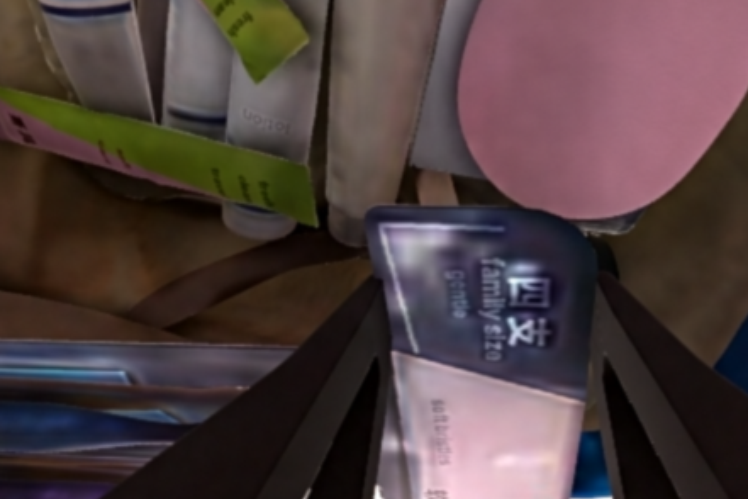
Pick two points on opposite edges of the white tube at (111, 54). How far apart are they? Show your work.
Physical size ≈ 2.5 cm
Edges: (62, 63), (142, 49)
Size in pixels = √((142 - 62)² + (63 - 49)²) = 81 px
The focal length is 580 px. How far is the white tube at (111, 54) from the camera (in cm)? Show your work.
Distance = focal length · physical size / size in pixels = 580 · 2.5 / 81 = 17.9 cm
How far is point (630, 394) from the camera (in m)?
0.082
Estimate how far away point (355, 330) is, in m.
0.085
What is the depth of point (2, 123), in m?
0.217
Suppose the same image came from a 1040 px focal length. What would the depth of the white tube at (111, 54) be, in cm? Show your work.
Distance = focal length · physical size / size in pixels = 1040 · 2.5 / 81 = 32.1 cm
